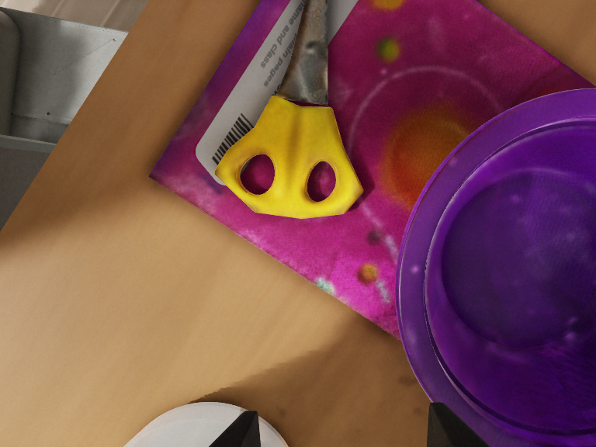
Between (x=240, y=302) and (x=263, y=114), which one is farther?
(x=240, y=302)

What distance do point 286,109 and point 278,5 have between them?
54mm

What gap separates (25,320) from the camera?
27.8 centimetres

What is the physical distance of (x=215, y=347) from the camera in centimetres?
27.5

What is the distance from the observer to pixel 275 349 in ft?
0.898

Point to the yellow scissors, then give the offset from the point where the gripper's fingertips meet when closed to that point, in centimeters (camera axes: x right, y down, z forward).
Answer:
(288,148), offset (-1.5, -8.3, 14.1)

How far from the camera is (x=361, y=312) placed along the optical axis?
0.262 metres

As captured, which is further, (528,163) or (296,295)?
(296,295)

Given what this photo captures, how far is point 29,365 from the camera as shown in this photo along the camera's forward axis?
28.0 cm

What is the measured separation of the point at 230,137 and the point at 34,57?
67.3 centimetres

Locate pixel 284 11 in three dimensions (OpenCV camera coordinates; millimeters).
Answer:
(-7, -108, 250)

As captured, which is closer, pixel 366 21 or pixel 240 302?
pixel 366 21

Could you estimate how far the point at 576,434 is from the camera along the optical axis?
0.207 metres

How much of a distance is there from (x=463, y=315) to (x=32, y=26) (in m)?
0.796

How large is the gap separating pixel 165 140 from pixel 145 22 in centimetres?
6.1

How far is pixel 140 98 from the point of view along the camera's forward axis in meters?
0.266

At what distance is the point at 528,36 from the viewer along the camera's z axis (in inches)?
10.00

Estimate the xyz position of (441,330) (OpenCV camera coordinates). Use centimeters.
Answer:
(6.7, 5.0, 22.6)
